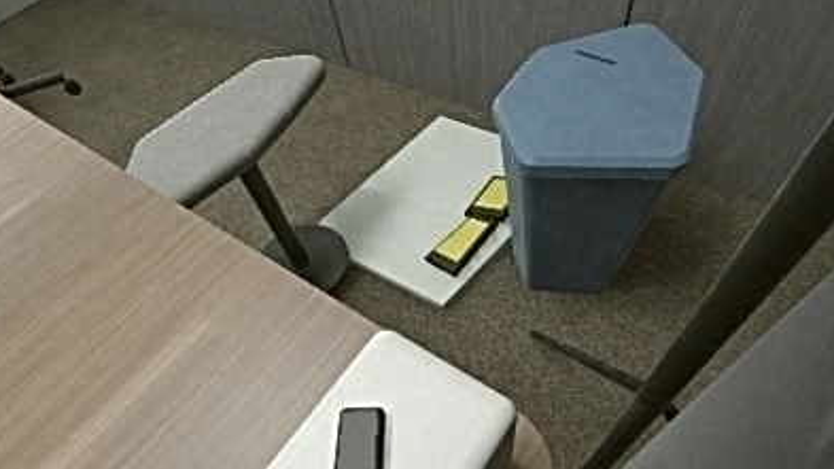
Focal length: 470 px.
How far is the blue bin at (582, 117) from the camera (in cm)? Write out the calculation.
Physical size: about 30.7 cm
Edges: (498, 97), (659, 200)
Size in the image = sqrt((659 - 498)^2 + (200 - 97)^2) = 191 px
Depth = focal length * physical size / size in the image = 470 * 30.7 / 191 = 75.5 cm
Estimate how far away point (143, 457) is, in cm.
18.2
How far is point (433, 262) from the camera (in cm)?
108.3
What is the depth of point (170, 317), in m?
0.218
